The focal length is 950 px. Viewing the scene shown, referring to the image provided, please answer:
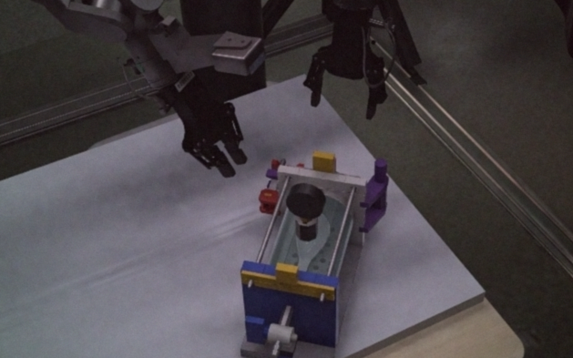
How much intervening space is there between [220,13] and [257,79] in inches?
6.49

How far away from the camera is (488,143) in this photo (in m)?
2.295

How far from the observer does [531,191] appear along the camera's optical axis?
2.159m

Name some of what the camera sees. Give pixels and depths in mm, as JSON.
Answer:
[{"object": "gauge", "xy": [314, 199], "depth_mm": 1088}, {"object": "yellow block", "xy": [318, 158], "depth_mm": 1174}]

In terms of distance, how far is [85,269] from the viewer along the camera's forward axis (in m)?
1.265

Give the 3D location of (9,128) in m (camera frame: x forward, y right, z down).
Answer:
(2.309, -0.673, -0.122)

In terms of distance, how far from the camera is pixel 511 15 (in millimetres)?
2646

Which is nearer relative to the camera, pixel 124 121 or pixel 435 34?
pixel 124 121

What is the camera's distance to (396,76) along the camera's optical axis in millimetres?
2436

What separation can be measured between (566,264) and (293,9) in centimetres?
109.0

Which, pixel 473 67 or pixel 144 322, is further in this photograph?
pixel 473 67

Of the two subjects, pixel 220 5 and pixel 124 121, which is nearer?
pixel 220 5

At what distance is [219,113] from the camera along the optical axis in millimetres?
1206

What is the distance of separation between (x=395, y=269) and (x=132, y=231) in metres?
0.364

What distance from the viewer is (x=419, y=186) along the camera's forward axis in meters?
2.199

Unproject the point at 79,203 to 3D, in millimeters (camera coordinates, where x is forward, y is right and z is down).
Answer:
(1348, -293, 35)

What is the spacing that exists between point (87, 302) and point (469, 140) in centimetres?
128.2

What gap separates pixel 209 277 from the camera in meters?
1.249
